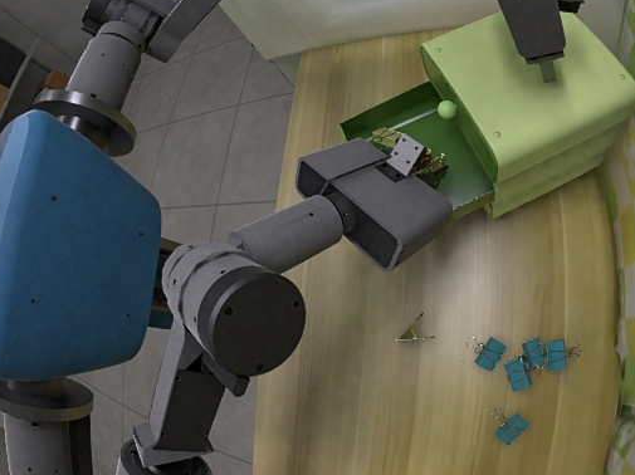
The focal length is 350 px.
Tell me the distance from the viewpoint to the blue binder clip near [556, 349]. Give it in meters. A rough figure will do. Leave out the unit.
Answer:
0.40
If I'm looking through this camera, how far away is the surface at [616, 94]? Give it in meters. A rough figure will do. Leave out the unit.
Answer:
0.26
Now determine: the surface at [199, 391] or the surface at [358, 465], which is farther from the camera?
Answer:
surface at [358, 465]
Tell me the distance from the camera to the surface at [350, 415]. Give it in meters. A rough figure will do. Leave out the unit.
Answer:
0.52
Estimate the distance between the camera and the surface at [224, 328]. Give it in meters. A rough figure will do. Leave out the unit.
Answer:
0.17
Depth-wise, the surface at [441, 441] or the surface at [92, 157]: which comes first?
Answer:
surface at [92, 157]
